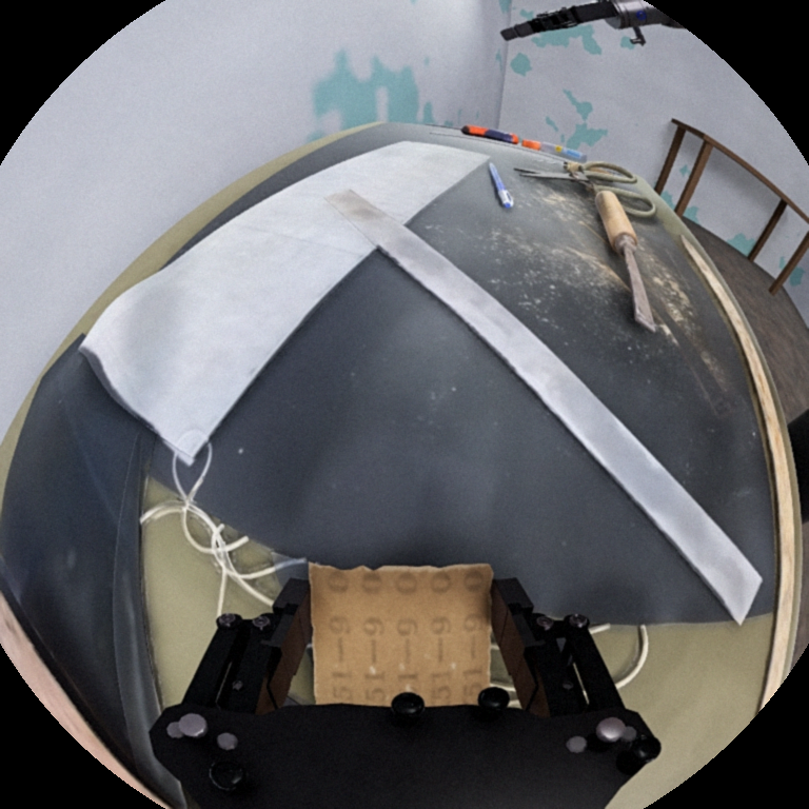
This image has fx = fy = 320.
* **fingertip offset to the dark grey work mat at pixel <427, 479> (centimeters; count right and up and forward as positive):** (+1, +3, +5)
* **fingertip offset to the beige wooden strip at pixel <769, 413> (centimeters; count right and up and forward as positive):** (+29, +6, +4)
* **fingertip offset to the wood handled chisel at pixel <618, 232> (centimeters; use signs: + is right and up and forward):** (+21, +23, +15)
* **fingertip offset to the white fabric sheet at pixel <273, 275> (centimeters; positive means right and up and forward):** (-10, +16, +13)
